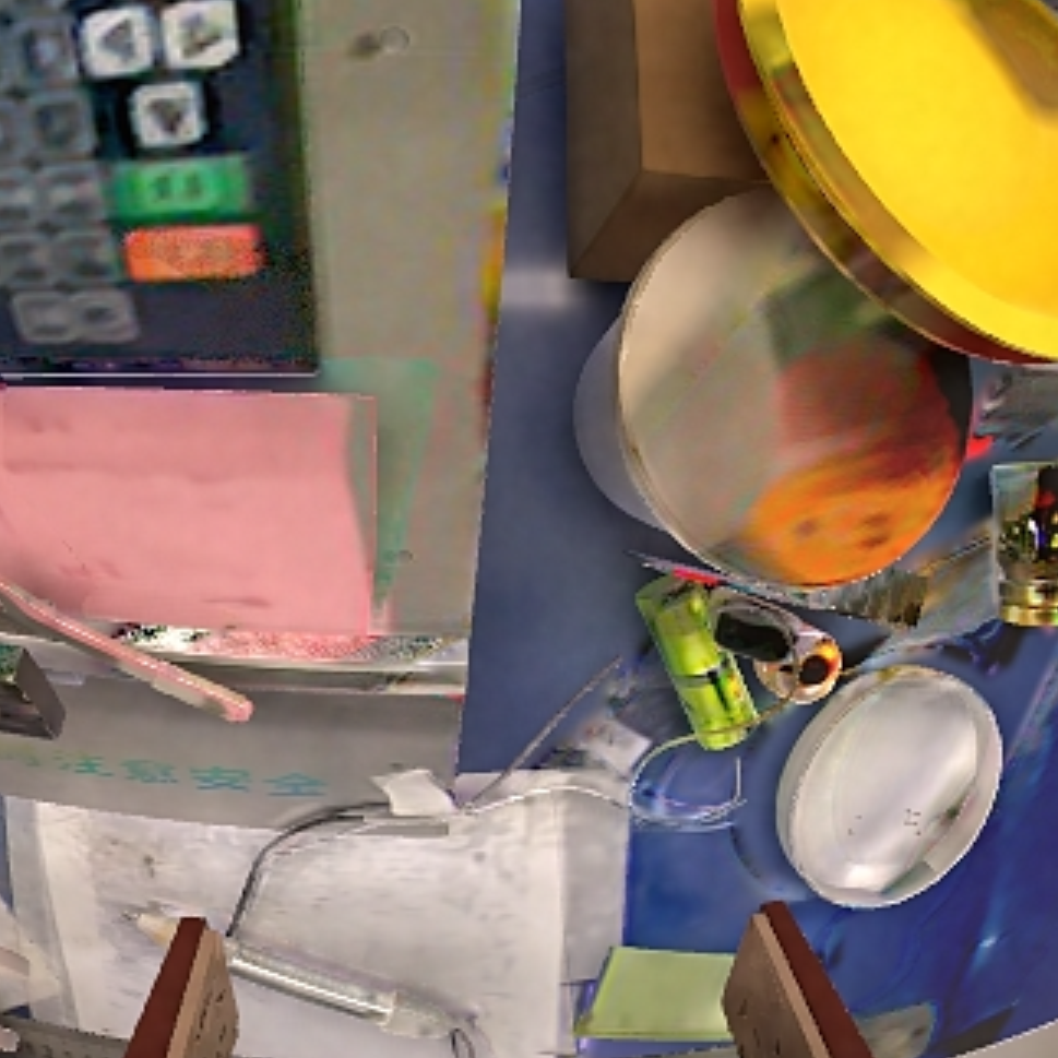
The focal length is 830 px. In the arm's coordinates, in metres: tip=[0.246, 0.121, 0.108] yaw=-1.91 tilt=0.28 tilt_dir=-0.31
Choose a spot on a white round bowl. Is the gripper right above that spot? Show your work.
White round bowl: at (915, 764)
Where the gripper would land: (454, 677)
Offset right in the image ≈ 0.193 m
Offset up in the image ≈ -0.051 m
Image right, in the arm's axes = (cos(yaw), sin(yaw)) = (cos(-1.91), sin(-1.91)) = (-0.333, -0.943)
Image up, in the arm's axes = (-sin(yaw), cos(yaw)) = (0.943, -0.333)
Move = offset right * image right + offset up * image up = 0.193 * (-0.333, -0.943) + (-0.051) * (0.943, -0.333) = (-0.112, -0.165) m
New position = tip + move = (0.246, 0.121) + (-0.112, -0.165) = (0.134, -0.044) m
Distance to move = sqrt((-0.112)^2 + (-0.165)^2) = 0.199 m
Lined up (within 0.02 m)? 0.199 >= 0.02, so no
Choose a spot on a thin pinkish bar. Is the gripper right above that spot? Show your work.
Thin pinkish bar: at (57, 623)
Where the gripper would land: (454, 677)
Offset right in the image ≈ -0.090 m
Offset up in the image ≈ 0.041 m
Image right, in the arm's axes = (cos(yaw), sin(yaw)) = (cos(-1.91), sin(-1.91)) = (-0.333, -0.943)
Image up, in the arm's axes = (-sin(yaw), cos(yaw)) = (0.943, -0.333)
Move = offset right * image right + offset up * image up = -0.090 * (-0.333, -0.943) + 0.041 * (0.943, -0.333) = (0.069, 0.071) m
New position = tip + move = (0.246, 0.121) + (0.069, 0.071) = (0.315, 0.192) m
Distance to move = sqrt(0.069^2 + 0.071^2) = 0.099 m
Lined up (within 0.02 m)? 0.099 >= 0.02, so no
